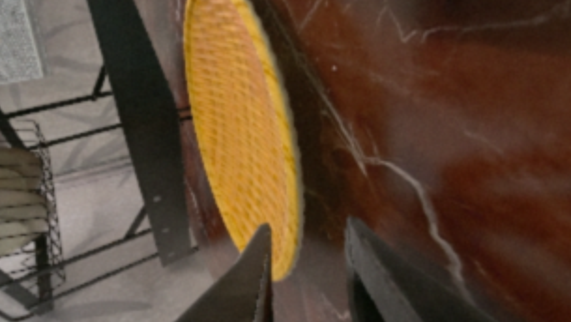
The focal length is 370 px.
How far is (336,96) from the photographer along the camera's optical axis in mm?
147

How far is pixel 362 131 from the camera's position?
13.8 cm

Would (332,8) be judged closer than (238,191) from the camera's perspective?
Yes

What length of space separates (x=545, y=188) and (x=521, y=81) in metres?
0.02

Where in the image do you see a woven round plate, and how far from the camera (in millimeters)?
(233,156), 266 millimeters

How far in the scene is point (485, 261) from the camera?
0.350 ft

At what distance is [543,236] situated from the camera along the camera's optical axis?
8.9 cm

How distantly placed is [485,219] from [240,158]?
0.575ft

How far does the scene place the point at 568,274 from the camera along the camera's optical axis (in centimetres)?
8.8

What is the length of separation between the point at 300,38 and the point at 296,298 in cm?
16.9

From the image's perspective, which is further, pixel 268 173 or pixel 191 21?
pixel 191 21

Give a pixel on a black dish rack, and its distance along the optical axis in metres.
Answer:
(128, 77), 0.337 metres

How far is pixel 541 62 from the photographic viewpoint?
0.247 feet

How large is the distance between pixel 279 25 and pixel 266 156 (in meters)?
0.07

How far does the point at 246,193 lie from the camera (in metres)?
0.25

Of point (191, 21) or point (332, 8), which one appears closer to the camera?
point (332, 8)

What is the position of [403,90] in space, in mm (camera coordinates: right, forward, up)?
(36, 113, 22)

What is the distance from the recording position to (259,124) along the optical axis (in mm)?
209

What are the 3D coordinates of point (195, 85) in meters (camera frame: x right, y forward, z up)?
(-0.071, 0.279, 0.061)
